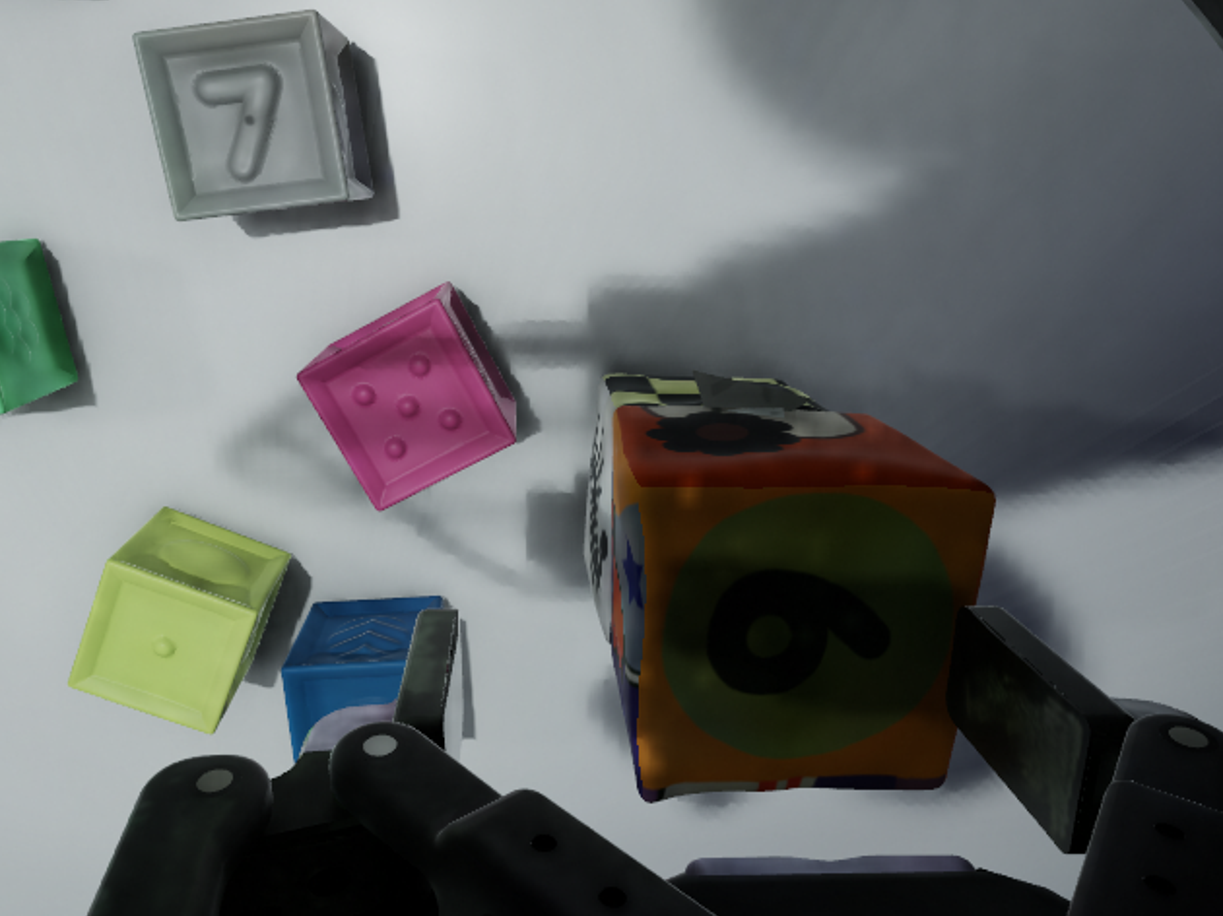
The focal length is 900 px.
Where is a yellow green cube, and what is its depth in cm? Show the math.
Position in the image: (187, 662)
Edges: (142, 712), (211, 524)
Apparent size = √((211 - 142)² + (712 - 524)²) = 200 px
Actual size ≈ 7.4 cm
Distance from the camera = focal length · actual size / apparent size = 900 · 7.4 / 200 = 33.3 cm
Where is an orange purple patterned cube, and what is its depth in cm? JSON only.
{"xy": [732, 587], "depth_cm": 19.8}
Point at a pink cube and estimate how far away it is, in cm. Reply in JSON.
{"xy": [400, 435], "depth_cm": 29.8}
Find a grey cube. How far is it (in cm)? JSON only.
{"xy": [276, 134], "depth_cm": 27.2}
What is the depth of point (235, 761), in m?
0.106
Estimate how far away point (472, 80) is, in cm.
31.4
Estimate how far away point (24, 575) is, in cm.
36.4
